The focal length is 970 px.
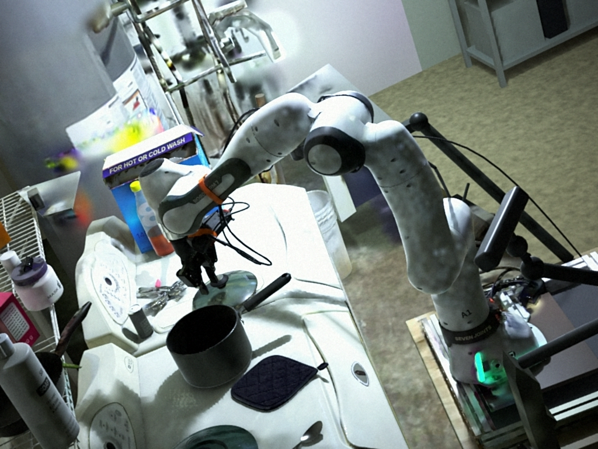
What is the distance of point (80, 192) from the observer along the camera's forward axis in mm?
3333

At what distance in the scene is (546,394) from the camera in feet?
6.90

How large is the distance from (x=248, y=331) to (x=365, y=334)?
1444 millimetres

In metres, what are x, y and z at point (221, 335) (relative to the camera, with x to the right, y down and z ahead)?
(-0.196, 0.280, 2.441)

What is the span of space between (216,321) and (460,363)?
63.3 centimetres

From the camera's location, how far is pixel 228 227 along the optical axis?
2068 millimetres

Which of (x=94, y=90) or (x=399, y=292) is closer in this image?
(x=94, y=90)

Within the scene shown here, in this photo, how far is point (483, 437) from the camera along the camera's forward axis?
2009 millimetres

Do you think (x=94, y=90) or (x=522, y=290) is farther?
(x=94, y=90)

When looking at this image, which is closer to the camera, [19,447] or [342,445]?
[342,445]

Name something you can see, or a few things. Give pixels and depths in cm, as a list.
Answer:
- white pump bottle [31, 397]: 174.3 cm
- black pot [207, 332]: 243.5 cm
- white jar [39, 290]: 223.4 cm
- dark pot holder [252, 391]: 223.0 cm

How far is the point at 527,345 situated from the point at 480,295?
0.572ft

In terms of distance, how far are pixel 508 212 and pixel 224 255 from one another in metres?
1.45

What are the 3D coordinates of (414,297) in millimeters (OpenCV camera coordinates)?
(468, 297, 3916)

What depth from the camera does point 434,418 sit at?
3318 mm

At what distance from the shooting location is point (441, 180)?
204.7cm

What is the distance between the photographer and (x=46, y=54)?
10.155ft

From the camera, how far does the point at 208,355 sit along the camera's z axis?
2.25 m
